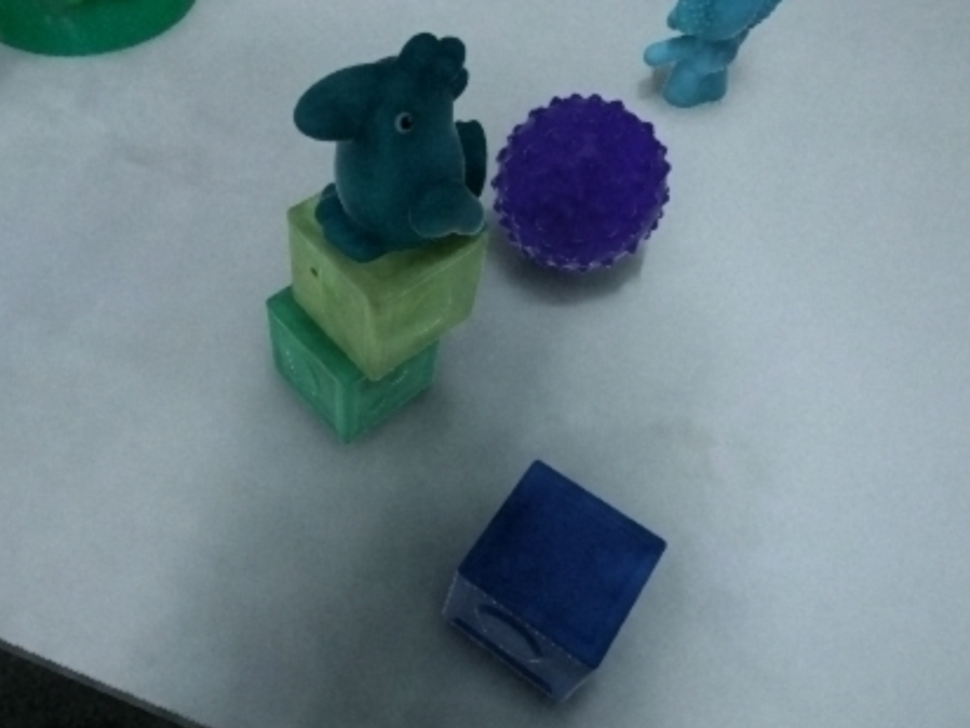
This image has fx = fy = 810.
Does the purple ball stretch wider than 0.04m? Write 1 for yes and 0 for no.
1

